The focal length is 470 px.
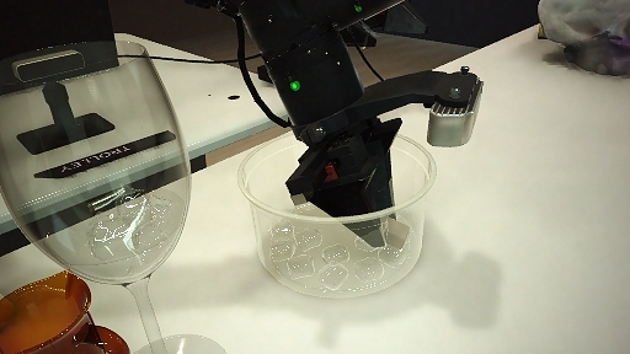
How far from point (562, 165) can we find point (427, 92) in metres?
0.290

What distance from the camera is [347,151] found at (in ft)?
0.986

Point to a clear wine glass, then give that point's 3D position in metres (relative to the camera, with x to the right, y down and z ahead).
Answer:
[68, 151], at (-0.090, -0.009, 0.173)

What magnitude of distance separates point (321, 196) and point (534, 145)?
0.319 meters

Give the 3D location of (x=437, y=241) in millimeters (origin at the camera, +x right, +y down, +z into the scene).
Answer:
(104, 55, 400)

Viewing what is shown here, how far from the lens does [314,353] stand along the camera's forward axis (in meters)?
0.307

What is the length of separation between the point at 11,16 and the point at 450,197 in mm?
757

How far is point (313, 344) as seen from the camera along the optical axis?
0.313 m

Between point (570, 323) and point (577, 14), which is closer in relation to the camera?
point (570, 323)

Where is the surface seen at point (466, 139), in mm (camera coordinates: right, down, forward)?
(91, -22, 282)

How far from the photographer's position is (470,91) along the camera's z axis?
0.289 m

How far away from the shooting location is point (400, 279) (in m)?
0.362

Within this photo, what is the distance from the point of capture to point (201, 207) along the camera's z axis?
0.470 m

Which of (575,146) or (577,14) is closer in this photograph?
(575,146)

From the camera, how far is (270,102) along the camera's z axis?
72.1 cm

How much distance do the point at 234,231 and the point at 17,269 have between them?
183 millimetres

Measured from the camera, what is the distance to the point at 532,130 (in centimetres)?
57.8

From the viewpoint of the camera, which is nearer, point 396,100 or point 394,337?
point 396,100
